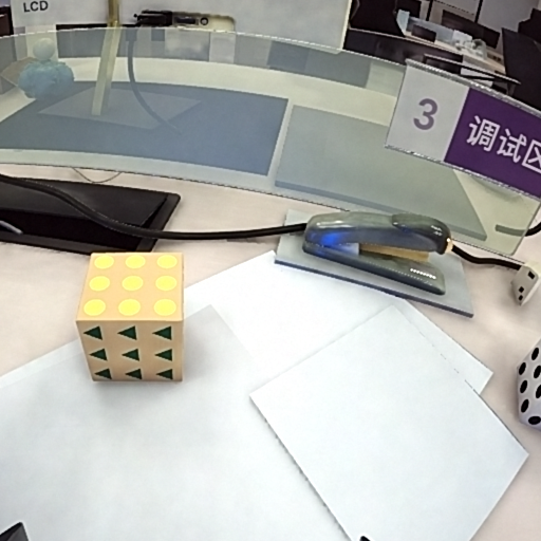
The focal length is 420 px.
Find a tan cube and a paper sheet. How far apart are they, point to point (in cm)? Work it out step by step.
Tan cube: at (150, 338), depth ~ 22.4 cm
Paper sheet: at (366, 417), depth ~ 24.4 cm
Gap in the image plane ~ 13.9 cm
Depth gap = 24.4 - 22.4 = 2.0 cm
Distance = sqrt(gap in the image plane**2 + depth gap**2) = sqrt(13.9**2 + 2.0**2) = 14.0 cm
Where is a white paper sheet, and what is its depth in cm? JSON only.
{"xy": [269, 302], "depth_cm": 30.9}
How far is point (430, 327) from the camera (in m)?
0.303
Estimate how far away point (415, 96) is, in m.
0.293
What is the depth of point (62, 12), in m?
0.470
